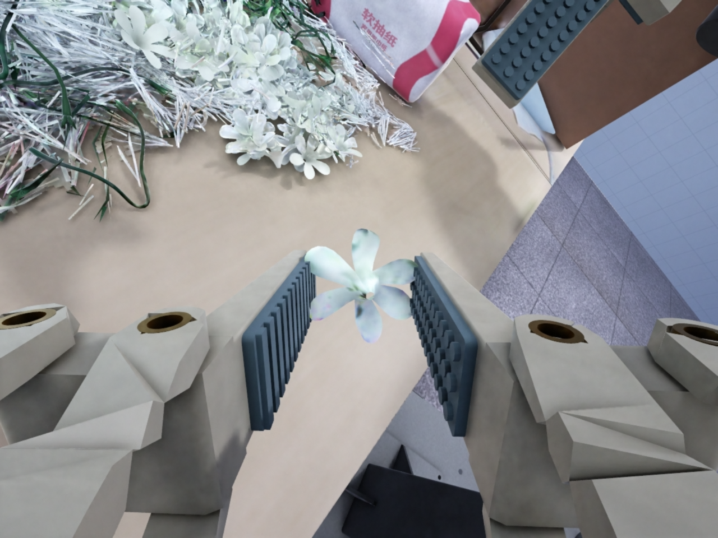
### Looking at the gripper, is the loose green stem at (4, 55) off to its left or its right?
left

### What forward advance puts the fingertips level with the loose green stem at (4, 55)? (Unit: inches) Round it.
about 2 inches

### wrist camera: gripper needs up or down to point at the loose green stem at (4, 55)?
up

